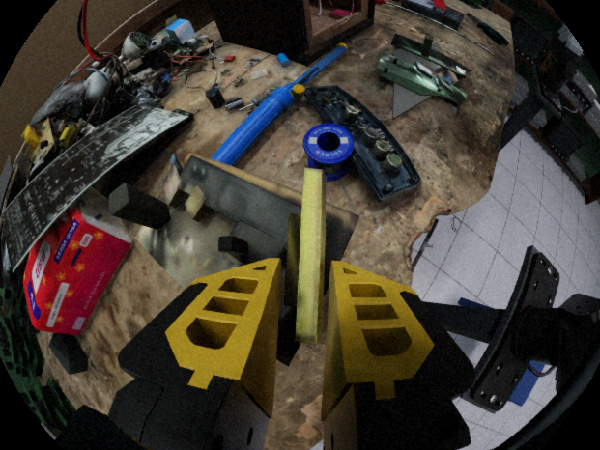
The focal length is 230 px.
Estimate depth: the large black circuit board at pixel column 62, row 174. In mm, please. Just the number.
167

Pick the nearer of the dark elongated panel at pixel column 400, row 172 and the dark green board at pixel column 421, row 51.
dark elongated panel

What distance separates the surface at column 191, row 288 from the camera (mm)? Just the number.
61

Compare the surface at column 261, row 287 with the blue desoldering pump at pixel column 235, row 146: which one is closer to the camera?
surface at column 261, row 287

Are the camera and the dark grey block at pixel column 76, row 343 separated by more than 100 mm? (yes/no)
yes

